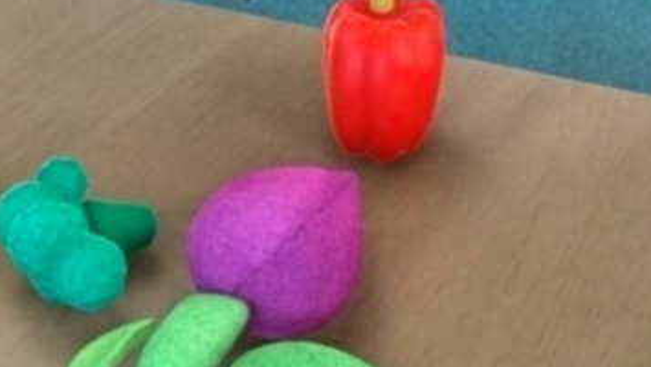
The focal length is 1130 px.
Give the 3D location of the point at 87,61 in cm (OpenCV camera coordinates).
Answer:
(-10.9, -5.6, 51.2)

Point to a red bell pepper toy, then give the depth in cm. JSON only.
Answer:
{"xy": [398, 77], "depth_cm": 40.5}

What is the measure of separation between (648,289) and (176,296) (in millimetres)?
149

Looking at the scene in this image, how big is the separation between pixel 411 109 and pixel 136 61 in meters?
0.153

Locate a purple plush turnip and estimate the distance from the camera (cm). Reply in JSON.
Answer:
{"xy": [270, 283], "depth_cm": 32.7}

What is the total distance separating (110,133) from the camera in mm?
458

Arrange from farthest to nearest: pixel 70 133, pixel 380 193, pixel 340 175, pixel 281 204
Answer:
pixel 70 133
pixel 380 193
pixel 340 175
pixel 281 204

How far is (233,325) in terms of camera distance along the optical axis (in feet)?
1.047

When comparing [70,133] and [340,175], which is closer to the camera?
[340,175]

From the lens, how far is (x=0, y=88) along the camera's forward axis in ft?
1.624

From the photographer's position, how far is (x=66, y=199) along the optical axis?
368 mm

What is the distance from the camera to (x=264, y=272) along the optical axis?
0.326 m

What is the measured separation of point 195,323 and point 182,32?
244mm

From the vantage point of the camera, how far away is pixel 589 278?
36.8 cm

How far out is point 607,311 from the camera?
1.165 feet

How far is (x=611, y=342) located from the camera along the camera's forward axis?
13.54 inches

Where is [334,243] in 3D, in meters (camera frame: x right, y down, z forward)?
(0.003, 0.017, 0.333)

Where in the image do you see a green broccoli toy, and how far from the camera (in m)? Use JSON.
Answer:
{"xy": [77, 263], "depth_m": 0.343}

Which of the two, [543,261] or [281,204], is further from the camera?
[543,261]

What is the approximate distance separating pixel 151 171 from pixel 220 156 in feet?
0.090
